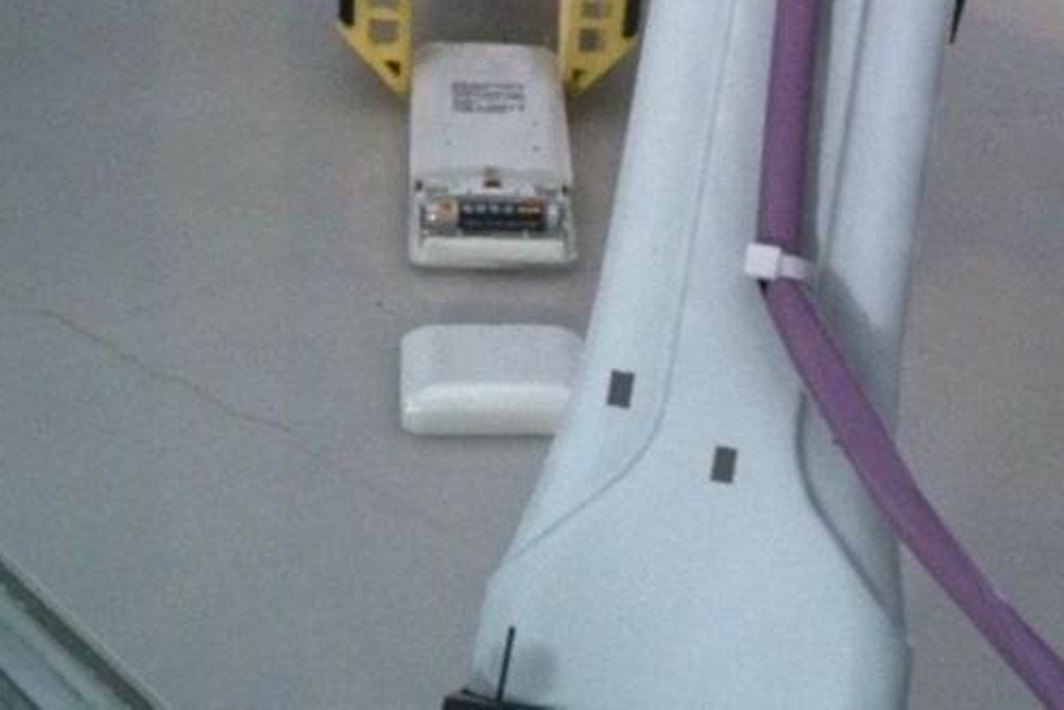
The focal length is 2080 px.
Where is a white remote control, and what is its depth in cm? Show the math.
Pixel: (460, 95)
Endpoints: (410, 154), (569, 157)
Apparent span = √((569 - 410)² + (157 - 154)²) = 159 px
Actual span ≈ 5.4 cm
Distance from the camera = focal length · actual span / apparent span = 2080 · 5.4 / 159 = 70.6 cm
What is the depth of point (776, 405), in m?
0.302
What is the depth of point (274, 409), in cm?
60.1
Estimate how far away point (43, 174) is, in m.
0.698
